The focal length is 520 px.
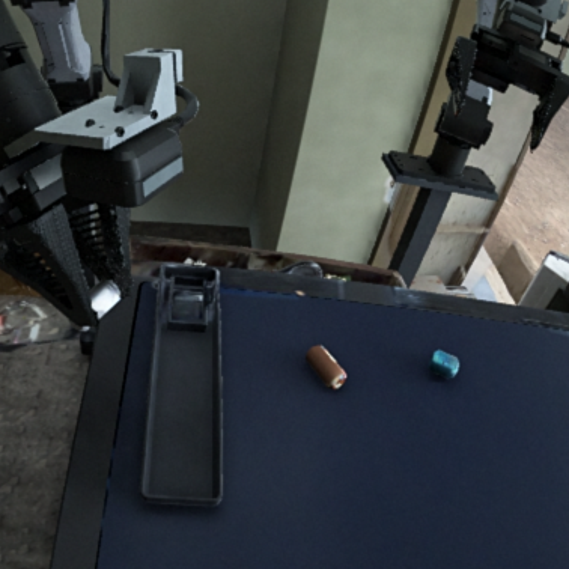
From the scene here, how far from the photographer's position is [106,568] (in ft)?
0.780

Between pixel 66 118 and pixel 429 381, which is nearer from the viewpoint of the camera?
pixel 66 118

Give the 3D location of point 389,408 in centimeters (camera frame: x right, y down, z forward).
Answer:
(7.8, 8.8, 36.5)

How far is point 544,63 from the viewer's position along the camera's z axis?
1.507 ft

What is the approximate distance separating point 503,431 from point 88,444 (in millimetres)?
307

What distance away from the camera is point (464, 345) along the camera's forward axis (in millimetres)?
434

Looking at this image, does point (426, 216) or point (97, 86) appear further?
point (426, 216)

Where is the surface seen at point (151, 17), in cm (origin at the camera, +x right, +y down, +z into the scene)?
(-40.4, -91.8, 156.2)

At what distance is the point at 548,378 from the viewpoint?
1.408 ft

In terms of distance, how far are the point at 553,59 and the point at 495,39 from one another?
6.3 cm

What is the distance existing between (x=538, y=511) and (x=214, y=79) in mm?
1742

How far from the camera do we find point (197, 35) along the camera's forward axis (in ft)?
5.370

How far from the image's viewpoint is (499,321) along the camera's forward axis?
0.470 m

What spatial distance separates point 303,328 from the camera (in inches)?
15.95

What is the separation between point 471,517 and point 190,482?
19.1cm

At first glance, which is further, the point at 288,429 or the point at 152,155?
the point at 288,429

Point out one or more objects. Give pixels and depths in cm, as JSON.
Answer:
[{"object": "long dark gray tray", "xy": [188, 465], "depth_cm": 29.5}]

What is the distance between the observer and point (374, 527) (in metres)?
0.293
